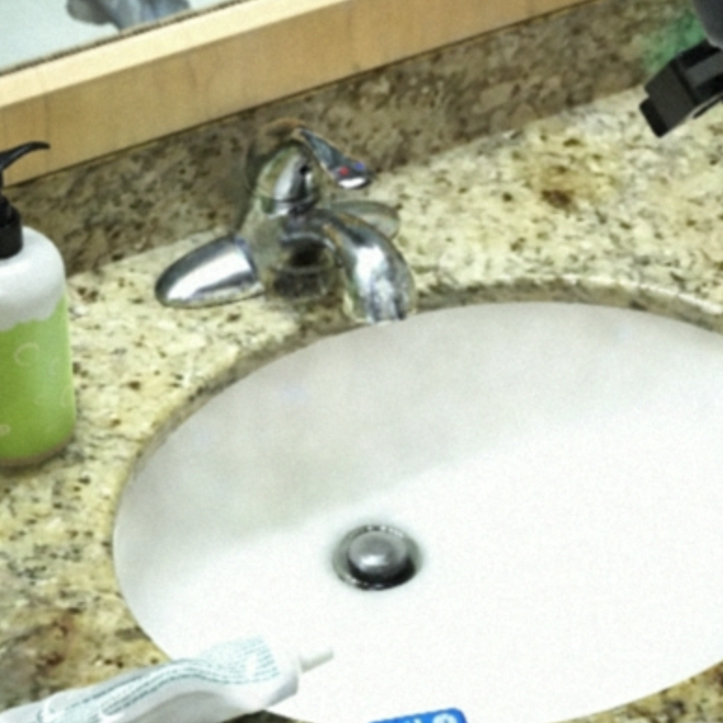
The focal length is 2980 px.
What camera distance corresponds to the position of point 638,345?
179.0cm

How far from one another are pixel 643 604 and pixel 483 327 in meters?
0.195

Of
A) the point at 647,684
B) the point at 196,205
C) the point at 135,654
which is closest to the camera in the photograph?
the point at 135,654

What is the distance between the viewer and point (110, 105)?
1.701 meters

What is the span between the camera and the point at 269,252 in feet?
5.684

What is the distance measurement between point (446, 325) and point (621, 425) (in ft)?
0.409

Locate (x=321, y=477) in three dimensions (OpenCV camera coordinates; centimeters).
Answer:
(-2.4, 7.1, 180.7)

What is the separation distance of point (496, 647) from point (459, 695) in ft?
0.164

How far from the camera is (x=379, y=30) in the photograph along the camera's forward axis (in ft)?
5.815

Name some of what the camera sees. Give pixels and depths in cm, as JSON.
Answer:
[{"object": "faucet", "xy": [286, 168], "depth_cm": 169.3}, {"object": "green soap bottle", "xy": [10, 375], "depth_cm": 158.5}, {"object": "white tube", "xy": [183, 707], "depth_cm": 145.6}, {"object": "metal tap", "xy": [334, 235], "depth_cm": 166.1}]

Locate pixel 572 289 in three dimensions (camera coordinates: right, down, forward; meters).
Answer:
(0.125, -0.042, 1.761)

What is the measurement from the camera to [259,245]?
68.17 inches

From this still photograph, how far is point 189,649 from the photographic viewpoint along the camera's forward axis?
1.690 m

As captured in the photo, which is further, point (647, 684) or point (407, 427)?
point (407, 427)

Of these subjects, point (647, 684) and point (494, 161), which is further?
point (494, 161)

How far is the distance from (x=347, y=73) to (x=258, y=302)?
0.152 meters

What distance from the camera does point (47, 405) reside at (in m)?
1.608

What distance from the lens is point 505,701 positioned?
1.679 meters
